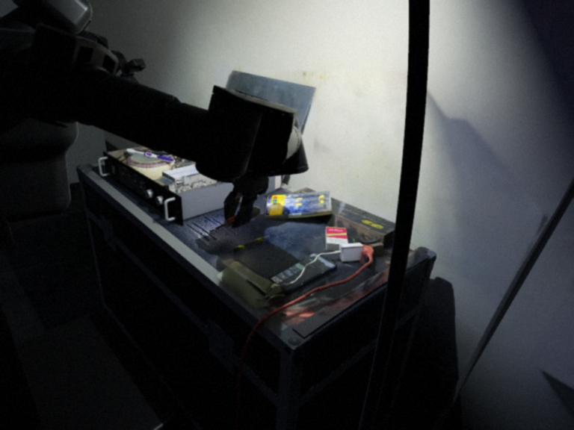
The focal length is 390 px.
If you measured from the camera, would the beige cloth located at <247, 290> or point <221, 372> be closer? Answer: The beige cloth located at <247, 290>, I think.
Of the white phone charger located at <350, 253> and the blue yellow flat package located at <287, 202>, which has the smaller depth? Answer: The white phone charger, I think.
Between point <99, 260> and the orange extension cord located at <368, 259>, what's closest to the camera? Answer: The orange extension cord located at <368, 259> is nearer.
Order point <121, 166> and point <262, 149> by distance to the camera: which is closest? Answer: Going with point <262, 149>.
